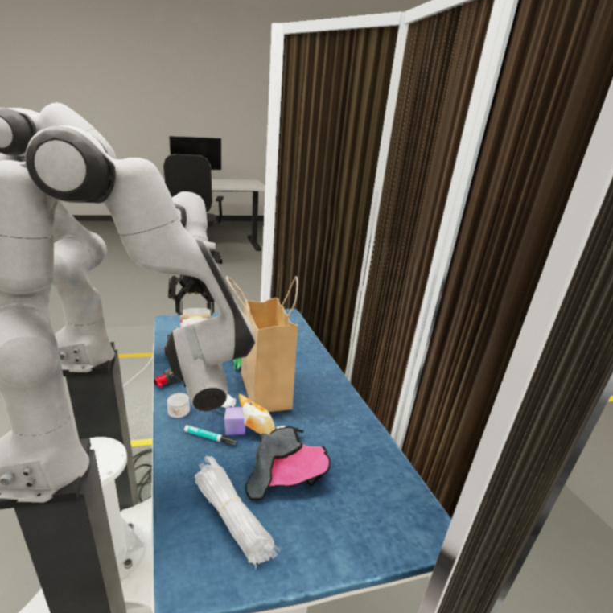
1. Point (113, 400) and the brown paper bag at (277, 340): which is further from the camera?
point (113, 400)
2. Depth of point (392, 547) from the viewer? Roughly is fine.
around 0.79 m
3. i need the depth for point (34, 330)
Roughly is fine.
around 0.66 m
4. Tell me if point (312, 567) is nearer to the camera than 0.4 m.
no
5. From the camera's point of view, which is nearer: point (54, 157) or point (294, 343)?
point (54, 157)
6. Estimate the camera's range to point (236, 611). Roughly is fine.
around 0.65 m
